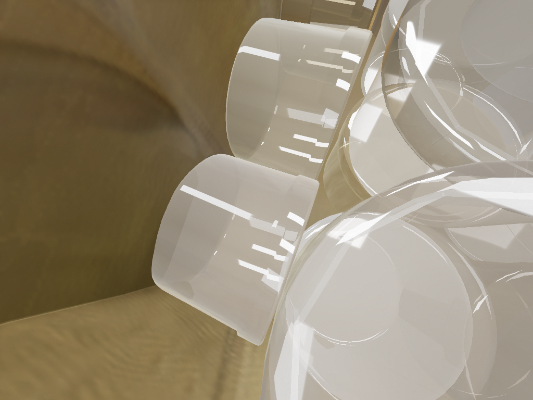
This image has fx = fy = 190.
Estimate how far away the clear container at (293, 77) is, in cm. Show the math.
Physical size ≈ 6.0 cm
Edge pixels: (231, 70), (344, 107)
Apparent size = √((344 − 231)² + (107 − 70)²) = 119 px
Distance = focal length × physical size / apparent size = 190 × 6.0 / 119 = 9.6 cm
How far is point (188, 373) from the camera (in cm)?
6.5
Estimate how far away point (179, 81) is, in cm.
7.3
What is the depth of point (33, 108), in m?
0.040
